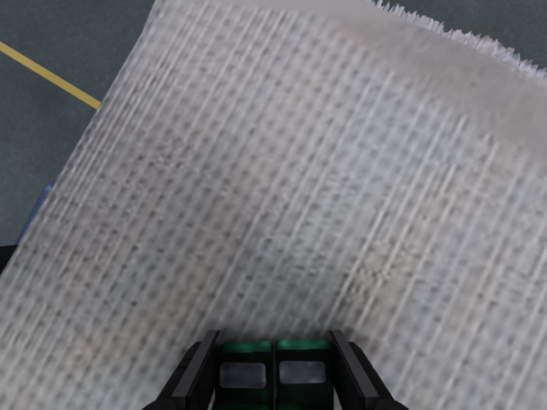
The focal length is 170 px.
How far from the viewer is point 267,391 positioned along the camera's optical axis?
8.3 centimetres

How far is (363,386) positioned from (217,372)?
6.5 centimetres

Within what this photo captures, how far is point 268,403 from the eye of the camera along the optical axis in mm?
83

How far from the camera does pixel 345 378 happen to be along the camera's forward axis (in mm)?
72

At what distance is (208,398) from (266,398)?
0.028 m

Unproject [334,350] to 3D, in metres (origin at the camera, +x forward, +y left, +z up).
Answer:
(0.084, -0.030, -0.071)

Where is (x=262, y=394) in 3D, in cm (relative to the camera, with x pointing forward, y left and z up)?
(8.3, 0.5, -9.1)

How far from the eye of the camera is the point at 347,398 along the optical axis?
69 mm

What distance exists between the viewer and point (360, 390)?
2.41 inches

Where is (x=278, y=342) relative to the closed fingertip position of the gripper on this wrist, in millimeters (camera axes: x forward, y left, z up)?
(-3, -2, 7)

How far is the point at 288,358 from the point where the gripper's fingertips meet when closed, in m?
0.012

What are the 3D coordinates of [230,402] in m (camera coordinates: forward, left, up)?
(0.083, 0.021, -0.095)

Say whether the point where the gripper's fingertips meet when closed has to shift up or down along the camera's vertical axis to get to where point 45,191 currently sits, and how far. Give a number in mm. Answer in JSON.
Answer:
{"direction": "up", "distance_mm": 126}

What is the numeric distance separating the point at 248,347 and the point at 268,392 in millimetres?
21

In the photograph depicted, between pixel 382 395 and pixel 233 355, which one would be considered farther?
pixel 233 355

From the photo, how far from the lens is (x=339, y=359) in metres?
0.078

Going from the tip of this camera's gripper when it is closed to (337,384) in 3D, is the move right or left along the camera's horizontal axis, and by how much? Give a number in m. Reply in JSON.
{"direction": "right", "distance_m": 0.029}

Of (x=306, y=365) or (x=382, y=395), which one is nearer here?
(x=382, y=395)

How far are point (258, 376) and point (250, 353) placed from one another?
11mm

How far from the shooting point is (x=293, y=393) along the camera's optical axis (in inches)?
3.27

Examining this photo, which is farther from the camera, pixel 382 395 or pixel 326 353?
pixel 326 353

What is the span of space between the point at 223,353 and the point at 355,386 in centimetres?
5.9

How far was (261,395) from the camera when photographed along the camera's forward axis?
8.3 centimetres

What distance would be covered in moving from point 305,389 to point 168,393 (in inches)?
2.39

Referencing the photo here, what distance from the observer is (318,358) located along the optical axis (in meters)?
0.084
